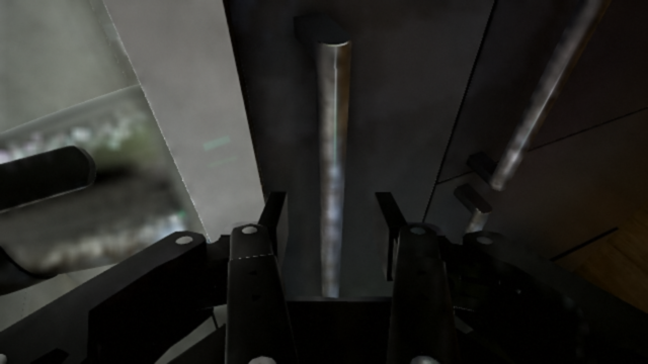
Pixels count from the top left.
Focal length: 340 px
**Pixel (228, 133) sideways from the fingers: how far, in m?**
left by 0.047

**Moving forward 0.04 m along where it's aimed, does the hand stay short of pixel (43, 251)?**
yes

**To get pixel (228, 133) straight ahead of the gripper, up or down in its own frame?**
up

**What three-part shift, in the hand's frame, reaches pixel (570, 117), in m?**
right by 0.238, up by 0.015, forward by 0.196

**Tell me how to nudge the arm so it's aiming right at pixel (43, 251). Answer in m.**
left by 0.211, down by 0.068

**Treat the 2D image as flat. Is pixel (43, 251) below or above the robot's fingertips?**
below

